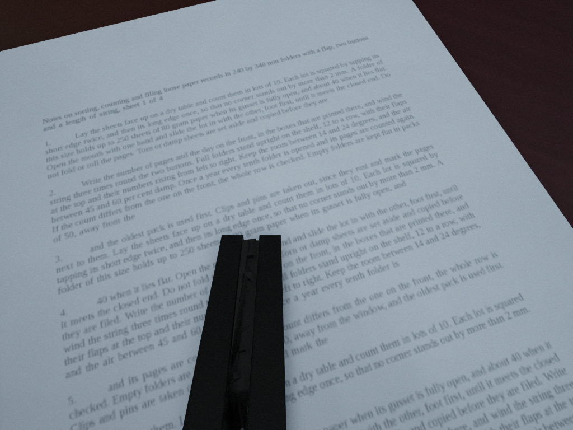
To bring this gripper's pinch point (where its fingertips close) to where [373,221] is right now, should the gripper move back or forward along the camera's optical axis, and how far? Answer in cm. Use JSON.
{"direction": "forward", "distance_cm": 2.1}

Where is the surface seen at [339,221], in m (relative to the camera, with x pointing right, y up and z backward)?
(0.020, -0.002, -0.151)

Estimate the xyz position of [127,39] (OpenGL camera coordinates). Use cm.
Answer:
(-7.6, 8.5, -19.4)

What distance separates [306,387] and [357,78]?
131 mm

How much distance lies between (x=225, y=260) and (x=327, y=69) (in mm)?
112

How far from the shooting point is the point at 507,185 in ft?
0.515

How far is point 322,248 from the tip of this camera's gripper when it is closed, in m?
0.029

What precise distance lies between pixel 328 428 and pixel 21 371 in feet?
0.327

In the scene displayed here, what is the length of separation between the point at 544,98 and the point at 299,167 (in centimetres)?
11.4

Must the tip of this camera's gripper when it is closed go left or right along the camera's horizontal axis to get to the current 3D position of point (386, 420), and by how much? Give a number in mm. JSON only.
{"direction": "right", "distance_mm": 41}

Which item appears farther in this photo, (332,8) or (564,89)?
(332,8)

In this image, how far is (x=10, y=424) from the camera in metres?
0.123

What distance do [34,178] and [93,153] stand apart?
0.080 feet

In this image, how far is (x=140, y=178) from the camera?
0.526 feet

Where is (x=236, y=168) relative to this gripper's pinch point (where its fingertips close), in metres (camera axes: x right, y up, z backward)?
(-0.010, 0.035, -0.032)

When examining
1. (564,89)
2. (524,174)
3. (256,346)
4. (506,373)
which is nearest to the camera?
(256,346)

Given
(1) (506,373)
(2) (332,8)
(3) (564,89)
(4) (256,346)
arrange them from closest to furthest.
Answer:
(4) (256,346), (1) (506,373), (3) (564,89), (2) (332,8)

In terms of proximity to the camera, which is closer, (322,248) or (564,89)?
(322,248)

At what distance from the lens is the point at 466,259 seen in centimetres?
14.4

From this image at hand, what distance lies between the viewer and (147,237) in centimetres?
14.9

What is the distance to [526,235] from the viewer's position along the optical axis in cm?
14.8

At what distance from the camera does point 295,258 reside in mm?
145

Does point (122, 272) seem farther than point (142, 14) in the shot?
No

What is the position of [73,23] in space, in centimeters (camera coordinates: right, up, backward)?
(-10.7, 9.6, -20.1)

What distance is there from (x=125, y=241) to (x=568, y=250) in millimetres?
162

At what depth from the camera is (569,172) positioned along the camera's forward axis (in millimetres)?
161

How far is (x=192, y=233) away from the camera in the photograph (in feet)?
0.491
